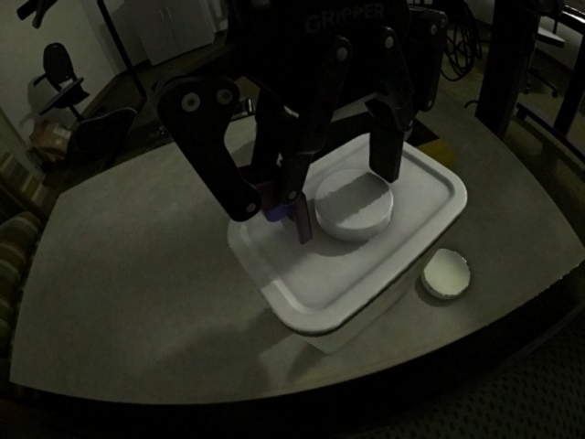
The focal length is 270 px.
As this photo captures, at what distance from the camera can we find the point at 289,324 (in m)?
0.134

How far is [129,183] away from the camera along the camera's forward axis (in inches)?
20.66

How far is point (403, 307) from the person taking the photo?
0.909 ft

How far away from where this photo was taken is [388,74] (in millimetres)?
92

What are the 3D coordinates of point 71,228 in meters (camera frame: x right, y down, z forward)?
(-0.521, 0.020, 0.481)

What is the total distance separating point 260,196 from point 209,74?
0.155 ft

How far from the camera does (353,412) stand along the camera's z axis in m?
0.545

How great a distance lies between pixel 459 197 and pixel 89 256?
22.81 inches

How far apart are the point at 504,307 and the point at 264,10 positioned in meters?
0.364

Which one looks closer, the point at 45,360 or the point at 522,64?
the point at 45,360

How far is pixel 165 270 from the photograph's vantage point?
1.201ft

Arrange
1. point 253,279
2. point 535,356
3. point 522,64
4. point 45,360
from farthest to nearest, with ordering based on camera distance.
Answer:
point 522,64 > point 45,360 > point 535,356 > point 253,279

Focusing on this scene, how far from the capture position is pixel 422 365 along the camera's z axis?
0.579 meters

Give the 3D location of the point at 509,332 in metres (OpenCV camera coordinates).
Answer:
(0.639, 0.332, 0.555)

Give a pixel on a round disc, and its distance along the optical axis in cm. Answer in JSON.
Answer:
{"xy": [454, 269], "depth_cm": 27.9}

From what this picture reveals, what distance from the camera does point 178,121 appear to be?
63mm

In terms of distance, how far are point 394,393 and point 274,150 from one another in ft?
2.297

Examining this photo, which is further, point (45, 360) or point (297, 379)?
point (45, 360)
